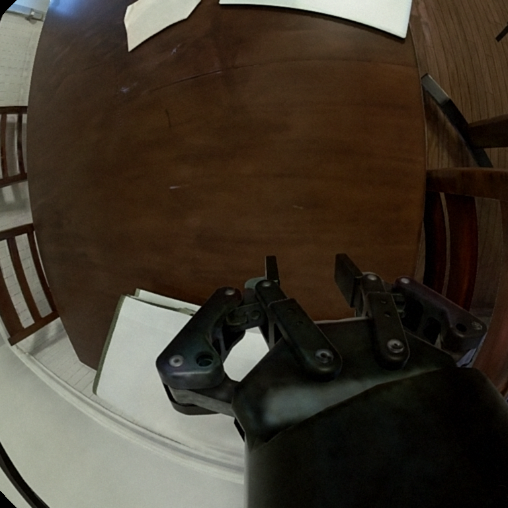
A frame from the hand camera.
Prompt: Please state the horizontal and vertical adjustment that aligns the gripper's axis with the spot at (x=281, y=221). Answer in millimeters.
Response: 3 mm right / 15 mm down

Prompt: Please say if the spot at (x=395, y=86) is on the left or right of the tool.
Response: right

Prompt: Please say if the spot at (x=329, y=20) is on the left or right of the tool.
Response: right

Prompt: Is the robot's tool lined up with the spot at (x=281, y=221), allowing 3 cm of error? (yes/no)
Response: yes

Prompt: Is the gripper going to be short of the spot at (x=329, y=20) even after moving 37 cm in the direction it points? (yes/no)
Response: no

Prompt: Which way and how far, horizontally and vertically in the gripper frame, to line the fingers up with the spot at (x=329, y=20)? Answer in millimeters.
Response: 73 mm right / 304 mm up

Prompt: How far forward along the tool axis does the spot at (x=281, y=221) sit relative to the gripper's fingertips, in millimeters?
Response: 191 mm

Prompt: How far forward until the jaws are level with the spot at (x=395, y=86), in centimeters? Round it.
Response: 16 cm

